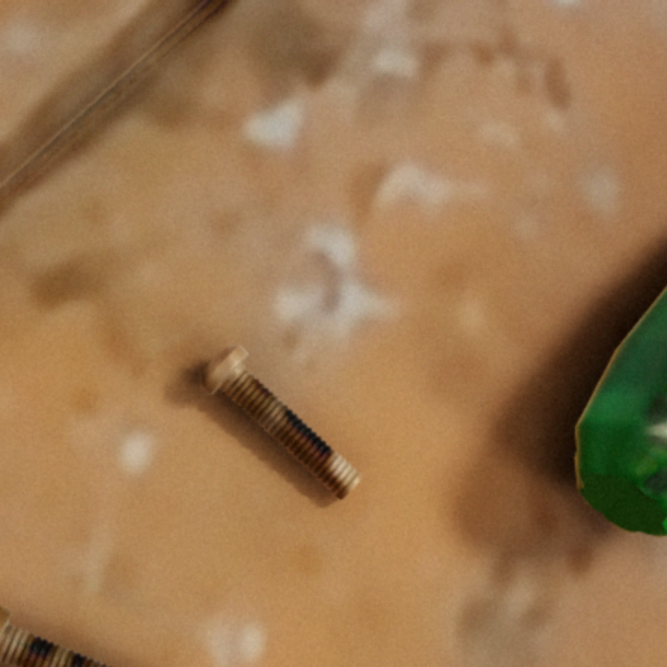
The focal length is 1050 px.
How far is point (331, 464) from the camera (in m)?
0.159
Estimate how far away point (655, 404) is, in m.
0.149
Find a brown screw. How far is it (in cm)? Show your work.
Position in the image: (289, 431)
Opposite edges: (213, 359), (348, 493)
Size in pixels = sqrt((348 - 213)^2 + (493 - 359)^2) = 190 px
Physical size: about 2.9 cm
Depth = focal length * physical size / size in pixels = 1050 * 2.9 / 190 = 16.0 cm
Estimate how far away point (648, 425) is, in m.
0.148
